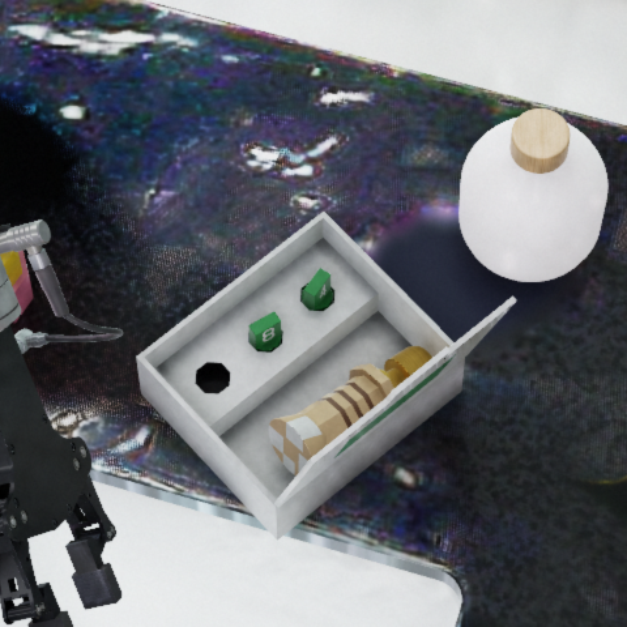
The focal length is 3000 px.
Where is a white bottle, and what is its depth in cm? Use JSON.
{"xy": [521, 212], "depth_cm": 154.1}
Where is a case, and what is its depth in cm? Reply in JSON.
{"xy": [222, 418], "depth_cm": 154.6}
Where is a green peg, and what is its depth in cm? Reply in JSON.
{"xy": [264, 327], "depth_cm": 154.7}
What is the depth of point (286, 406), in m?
1.568
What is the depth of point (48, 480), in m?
1.382
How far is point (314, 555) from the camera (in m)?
1.564
